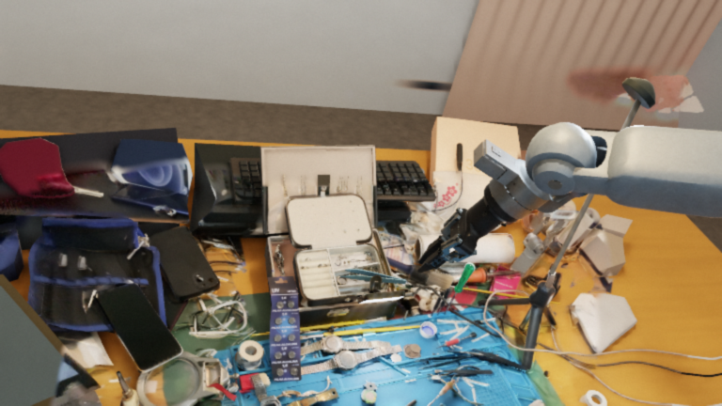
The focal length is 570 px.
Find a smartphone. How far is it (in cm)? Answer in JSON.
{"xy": [129, 315], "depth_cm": 91.8}
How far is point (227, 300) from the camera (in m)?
1.041
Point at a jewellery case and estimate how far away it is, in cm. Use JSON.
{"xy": [337, 225], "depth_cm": 107.0}
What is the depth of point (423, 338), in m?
1.059
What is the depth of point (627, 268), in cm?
135.1
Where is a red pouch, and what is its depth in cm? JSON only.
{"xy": [37, 162], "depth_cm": 102.4}
